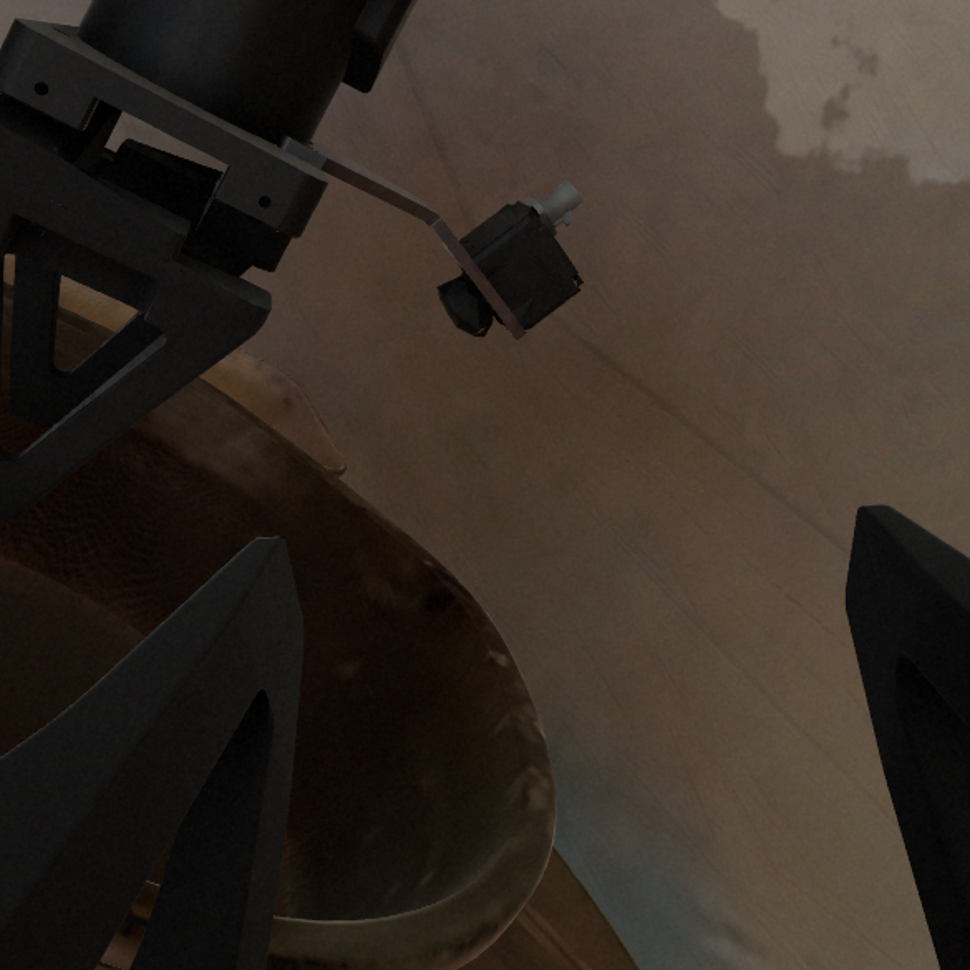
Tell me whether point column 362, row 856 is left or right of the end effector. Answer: left
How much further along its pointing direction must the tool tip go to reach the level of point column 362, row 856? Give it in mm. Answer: approx. 96 millimetres
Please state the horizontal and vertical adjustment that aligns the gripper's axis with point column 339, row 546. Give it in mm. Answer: 69 millimetres left; 188 millimetres down
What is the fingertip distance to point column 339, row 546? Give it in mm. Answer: approx. 288 millimetres
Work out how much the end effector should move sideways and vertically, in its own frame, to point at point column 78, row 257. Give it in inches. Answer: 3.6 inches left; 0.8 inches down
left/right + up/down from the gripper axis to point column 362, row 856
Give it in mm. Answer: 49 millimetres left; 202 millimetres down
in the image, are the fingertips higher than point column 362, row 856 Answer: yes
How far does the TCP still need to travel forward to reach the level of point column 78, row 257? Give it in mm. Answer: approx. 111 millimetres
